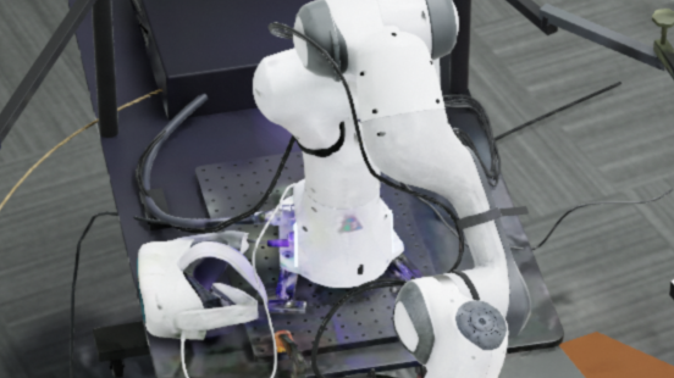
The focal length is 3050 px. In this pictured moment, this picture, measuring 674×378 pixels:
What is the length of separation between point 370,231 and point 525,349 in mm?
288

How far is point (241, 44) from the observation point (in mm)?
4908

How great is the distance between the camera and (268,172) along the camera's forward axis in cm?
477.6

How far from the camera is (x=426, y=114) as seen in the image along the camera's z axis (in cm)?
390.4

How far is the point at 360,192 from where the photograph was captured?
4.424 meters

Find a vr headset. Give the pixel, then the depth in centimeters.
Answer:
[186, 294], 444.3 centimeters

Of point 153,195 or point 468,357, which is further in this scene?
point 153,195

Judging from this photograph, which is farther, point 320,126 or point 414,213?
point 414,213

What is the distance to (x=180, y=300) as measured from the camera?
14.569 feet

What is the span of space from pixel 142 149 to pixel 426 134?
3.380 feet

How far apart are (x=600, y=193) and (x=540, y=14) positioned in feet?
4.564

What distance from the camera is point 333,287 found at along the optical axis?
4.514 metres

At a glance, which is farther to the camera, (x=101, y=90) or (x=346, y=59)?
(x=101, y=90)

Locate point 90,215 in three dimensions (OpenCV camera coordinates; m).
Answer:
(-0.476, 0.051, 5.894)

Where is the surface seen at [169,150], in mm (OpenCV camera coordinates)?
(-267, -61, 4839)

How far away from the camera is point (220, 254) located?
446.3cm

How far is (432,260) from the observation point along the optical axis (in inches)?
182.41

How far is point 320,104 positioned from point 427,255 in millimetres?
420
